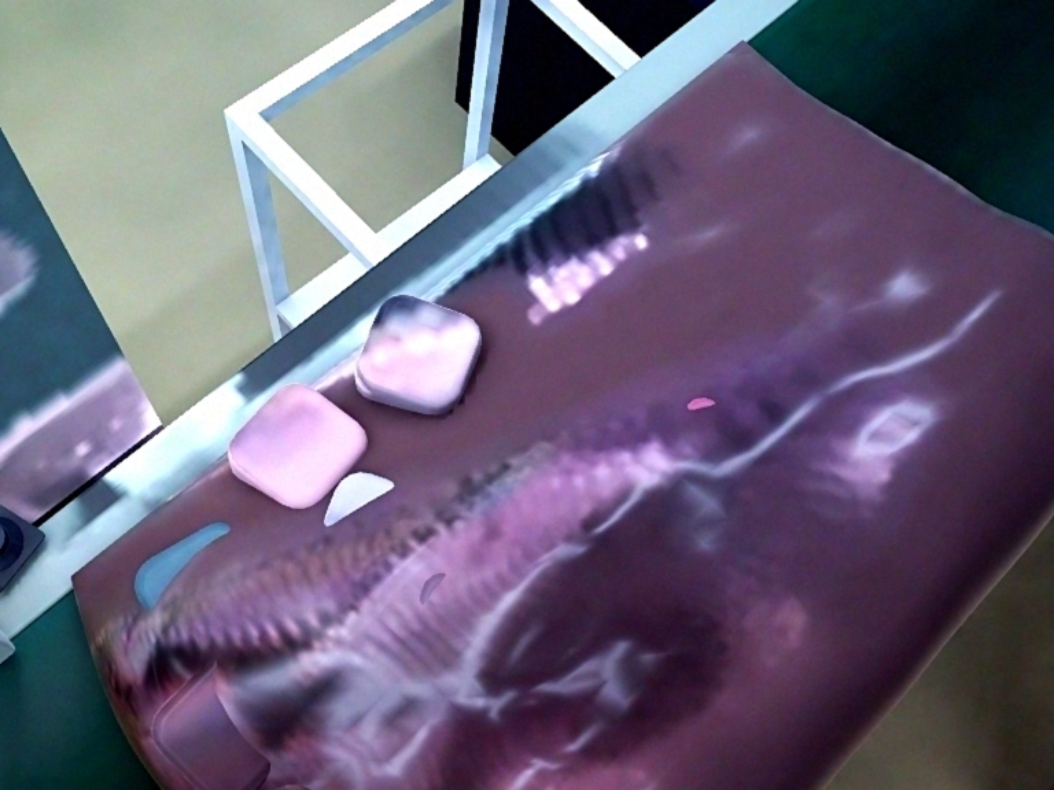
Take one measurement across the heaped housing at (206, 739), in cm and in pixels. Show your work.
Physical span ≈ 4.5 cm
Edge pixels: (169, 760), (235, 725)
Span in pixels = √((235 - 169)² + (760 - 725)²) = 75 px
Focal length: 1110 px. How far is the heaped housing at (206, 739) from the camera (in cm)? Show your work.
Distance from the camera = focal length × physical span / span in pixels = 1110 × 4.5 / 75 = 66.6 cm
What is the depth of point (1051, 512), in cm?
81.7
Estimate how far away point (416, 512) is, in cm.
77.6
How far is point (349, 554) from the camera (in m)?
0.759
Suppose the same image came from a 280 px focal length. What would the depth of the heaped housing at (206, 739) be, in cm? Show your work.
Distance from the camera = focal length × physical span / span in pixels = 280 × 4.5 / 75 = 16.8 cm
